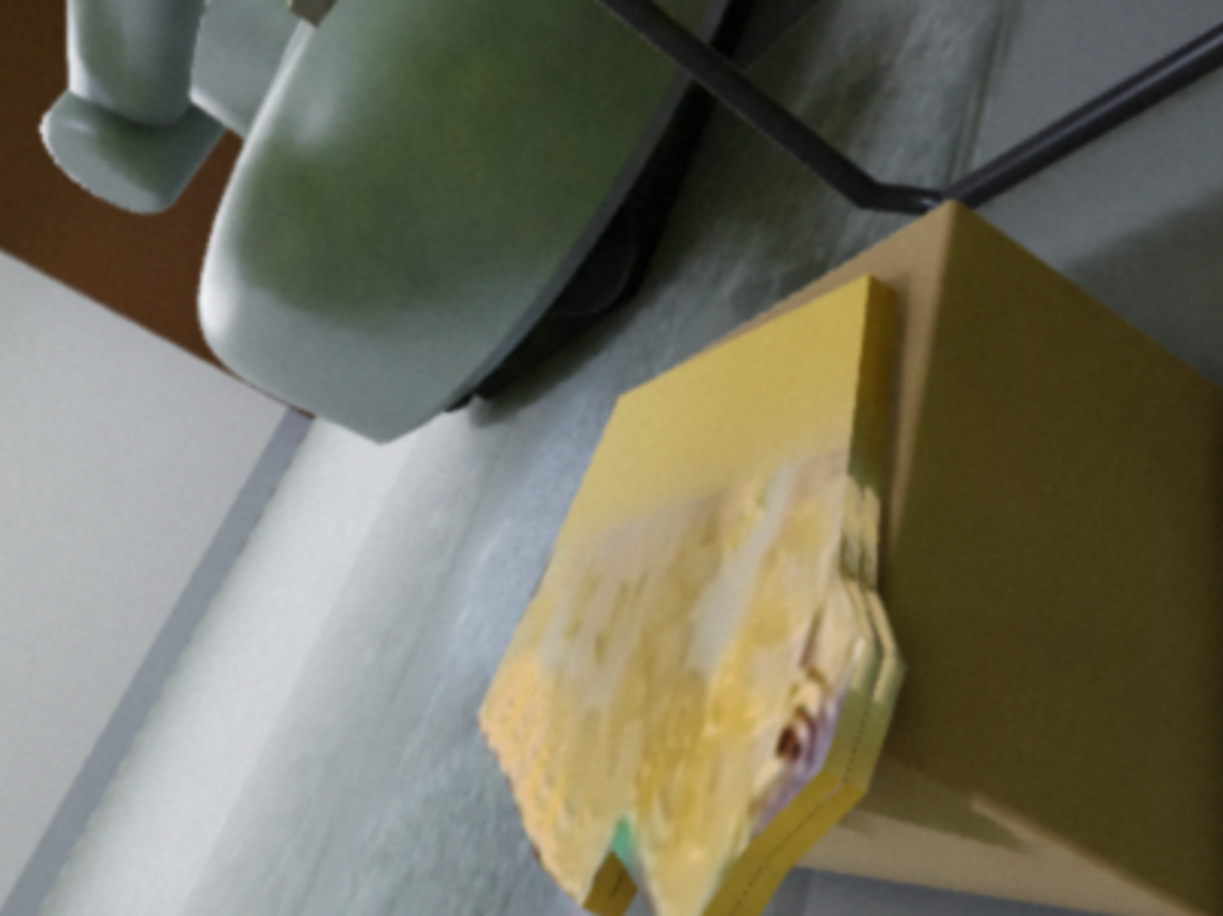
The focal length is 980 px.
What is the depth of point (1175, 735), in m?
0.174
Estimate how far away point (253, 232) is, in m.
0.590
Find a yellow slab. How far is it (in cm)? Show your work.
Position in the image: (720, 611)
Edge pixels: (587, 909), (871, 276)
Span in pixels = sqrt((871 - 587)^2 + (909 - 276)^2) = 694 px
True span ≈ 12.9 cm
Depth = focal length * true span / span in pixels = 980 * 12.9 / 694 = 18.2 cm
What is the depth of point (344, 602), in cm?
100.2
